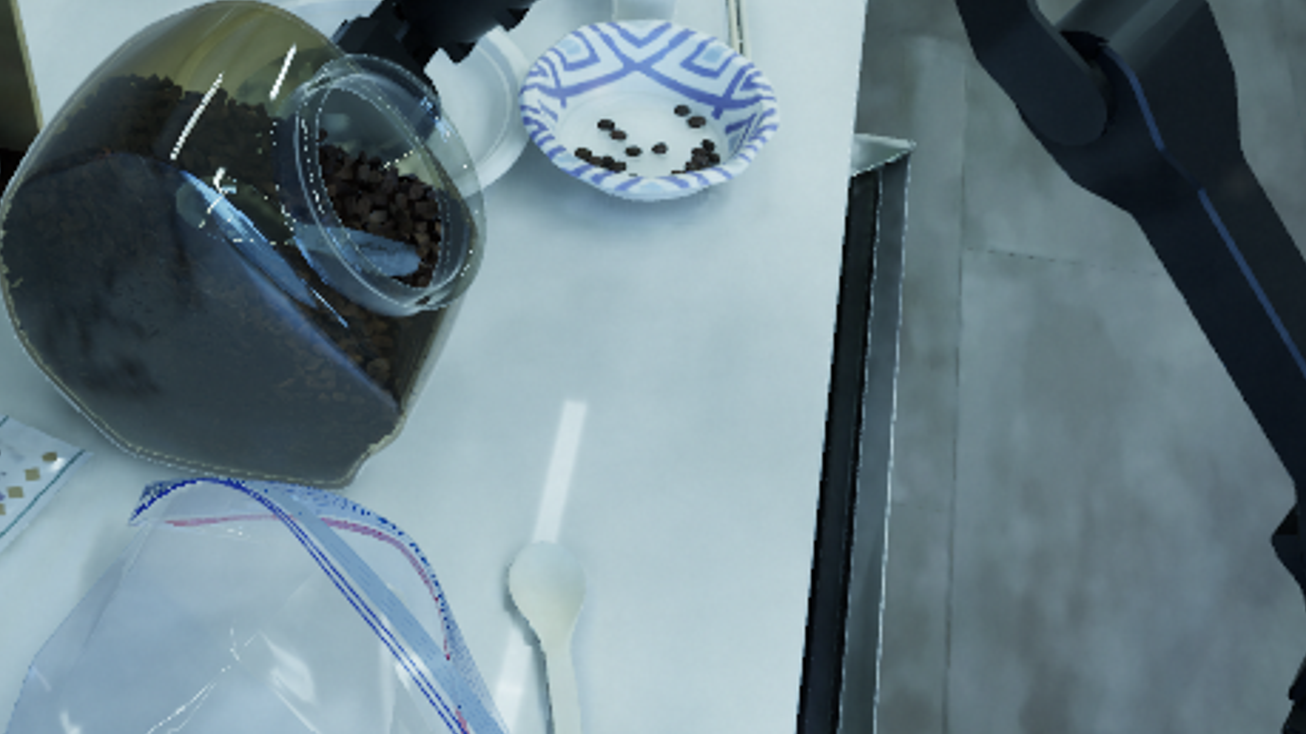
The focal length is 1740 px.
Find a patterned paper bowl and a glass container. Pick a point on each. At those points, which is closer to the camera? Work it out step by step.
Patterned paper bowl: pixel (707, 78), depth ~ 105.5 cm
Glass container: pixel (229, 285), depth ~ 76.3 cm
Comparison: 76.3 < 105.5
Closer to the camera: glass container
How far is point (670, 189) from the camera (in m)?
0.967
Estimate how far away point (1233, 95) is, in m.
0.727
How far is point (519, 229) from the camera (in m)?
0.999
